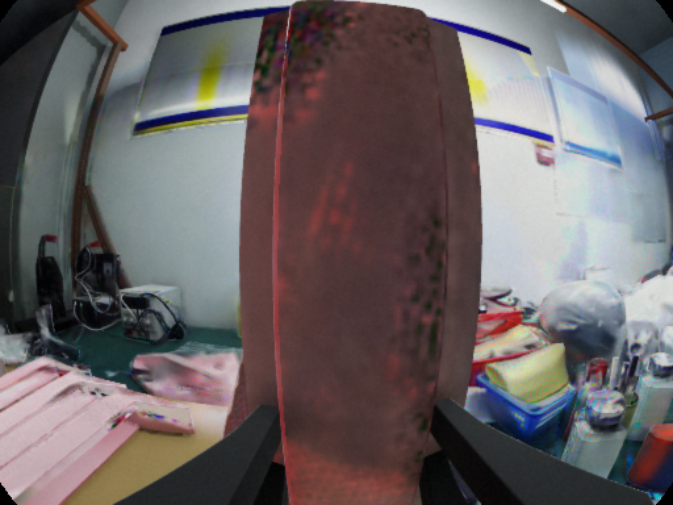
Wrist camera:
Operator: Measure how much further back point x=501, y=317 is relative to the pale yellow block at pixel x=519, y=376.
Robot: 33.8 centimeters
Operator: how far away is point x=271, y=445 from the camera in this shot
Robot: 5.1 centimeters
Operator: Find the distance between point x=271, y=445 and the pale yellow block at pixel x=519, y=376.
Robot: 49.2 centimeters
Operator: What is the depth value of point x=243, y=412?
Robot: 17.8 centimeters
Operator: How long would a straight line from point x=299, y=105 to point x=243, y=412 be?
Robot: 20.4 centimeters
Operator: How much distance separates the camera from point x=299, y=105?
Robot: 5.6 centimeters
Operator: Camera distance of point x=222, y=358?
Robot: 50.9 centimeters
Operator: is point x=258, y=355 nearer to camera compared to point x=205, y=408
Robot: yes
